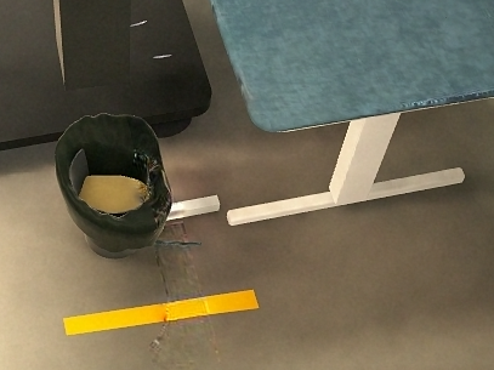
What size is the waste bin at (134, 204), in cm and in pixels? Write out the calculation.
True size ≈ 30.8 cm
Edges: (95, 116), (133, 253)
Apparent size = √((133 - 95)² + (253 - 116)²) = 142 px
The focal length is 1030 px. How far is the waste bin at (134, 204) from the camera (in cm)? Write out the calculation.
Depth = focal length × true size / apparent size = 1030 × 30.8 / 142 = 223.4 cm
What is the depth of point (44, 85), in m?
2.46
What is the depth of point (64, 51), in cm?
209.9
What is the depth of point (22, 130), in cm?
239.2
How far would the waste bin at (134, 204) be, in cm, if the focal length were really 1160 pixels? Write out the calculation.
Depth = focal length × true size / apparent size = 1160 × 30.8 / 142 = 251.6 cm
